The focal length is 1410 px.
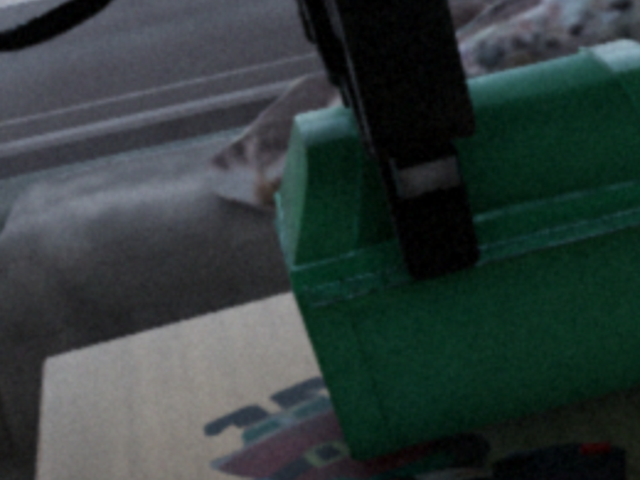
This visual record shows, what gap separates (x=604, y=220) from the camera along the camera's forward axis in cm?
40.7

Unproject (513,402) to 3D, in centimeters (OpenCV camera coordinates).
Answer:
(6.0, 5.1, 43.4)

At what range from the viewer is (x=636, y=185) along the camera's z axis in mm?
409

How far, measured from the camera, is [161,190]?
66.85 inches

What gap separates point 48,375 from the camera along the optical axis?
0.558 meters

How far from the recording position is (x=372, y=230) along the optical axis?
410mm

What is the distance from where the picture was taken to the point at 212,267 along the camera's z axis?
163.9 cm

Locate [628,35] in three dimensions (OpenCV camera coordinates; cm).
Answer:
(34.4, -22.8, 155.8)

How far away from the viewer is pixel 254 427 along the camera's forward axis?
47.5 centimetres

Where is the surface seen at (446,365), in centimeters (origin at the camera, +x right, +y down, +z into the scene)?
(3.8, 3.8, 42.5)

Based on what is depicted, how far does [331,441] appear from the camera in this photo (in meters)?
0.453

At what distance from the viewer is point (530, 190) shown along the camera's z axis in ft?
1.357
